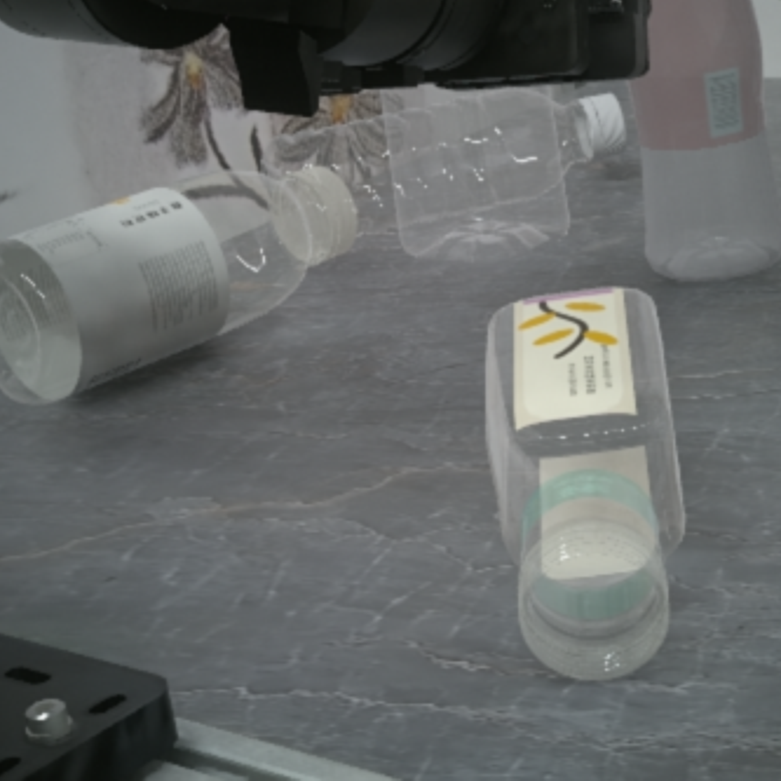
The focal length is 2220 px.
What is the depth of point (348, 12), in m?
0.644
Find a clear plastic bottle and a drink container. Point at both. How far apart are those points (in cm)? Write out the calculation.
Clear plastic bottle: pixel (566, 444), depth ≈ 61.7 cm
Drink container: pixel (231, 228), depth ≈ 90.9 cm
Offset across the image ≈ 13.6 cm
Depth offset = 90.9 - 61.7 = 29.2 cm
Straight-line distance = sqrt(offset across the image^2 + depth offset^2) = sqrt(13.6^2 + 29.2^2) = 32.2 cm
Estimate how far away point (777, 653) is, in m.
0.582
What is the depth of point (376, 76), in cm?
70.7
